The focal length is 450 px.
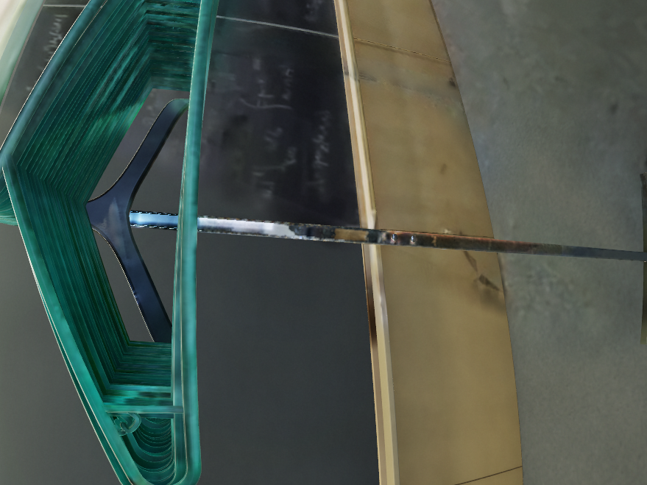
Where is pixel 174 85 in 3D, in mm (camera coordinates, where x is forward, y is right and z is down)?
(478, -173, -181)

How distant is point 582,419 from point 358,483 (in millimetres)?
856

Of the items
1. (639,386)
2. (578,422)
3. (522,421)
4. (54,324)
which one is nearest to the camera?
(54,324)

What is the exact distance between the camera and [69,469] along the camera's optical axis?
3.730 ft

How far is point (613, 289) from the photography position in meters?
1.329

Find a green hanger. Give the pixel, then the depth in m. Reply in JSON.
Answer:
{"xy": [188, 265], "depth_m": 0.247}

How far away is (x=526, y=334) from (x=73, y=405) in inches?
68.04

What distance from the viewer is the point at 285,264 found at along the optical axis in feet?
5.309

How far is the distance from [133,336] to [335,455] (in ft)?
2.592

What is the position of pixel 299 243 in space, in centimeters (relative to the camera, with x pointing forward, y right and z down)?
(166.4, -9.0, 0.5)

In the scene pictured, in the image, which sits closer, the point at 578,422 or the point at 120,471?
the point at 120,471

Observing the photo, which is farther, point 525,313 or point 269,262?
point 525,313

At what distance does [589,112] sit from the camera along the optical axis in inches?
56.54

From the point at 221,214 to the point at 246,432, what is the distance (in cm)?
77.1

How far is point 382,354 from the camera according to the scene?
1575 mm

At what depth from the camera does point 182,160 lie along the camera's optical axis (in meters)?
1.621

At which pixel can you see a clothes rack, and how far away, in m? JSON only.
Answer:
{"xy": [515, 248], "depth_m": 0.869}

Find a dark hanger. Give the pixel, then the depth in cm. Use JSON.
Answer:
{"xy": [108, 224], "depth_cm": 55.9}

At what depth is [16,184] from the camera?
216 mm

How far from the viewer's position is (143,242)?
57.96 inches
